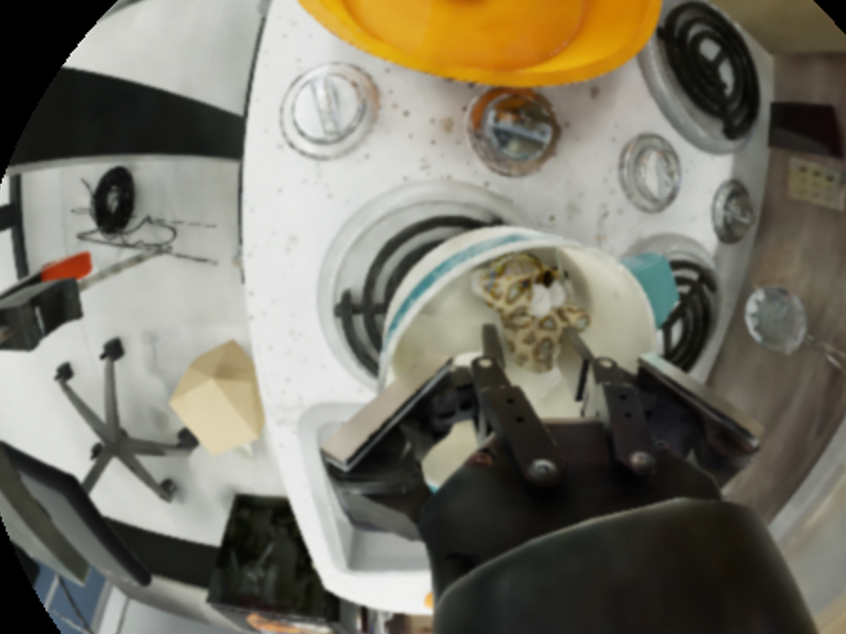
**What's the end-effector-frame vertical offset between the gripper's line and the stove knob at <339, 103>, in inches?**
I'd say 4.7in up.

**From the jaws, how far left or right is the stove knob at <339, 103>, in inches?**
Approximately 3.5in left.

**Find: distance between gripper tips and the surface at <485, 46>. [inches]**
About 5.8in.

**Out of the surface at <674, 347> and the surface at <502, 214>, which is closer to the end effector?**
Closest is the surface at <502, 214>.

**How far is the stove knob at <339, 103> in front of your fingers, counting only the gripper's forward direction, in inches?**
0.4in from the fingertips.

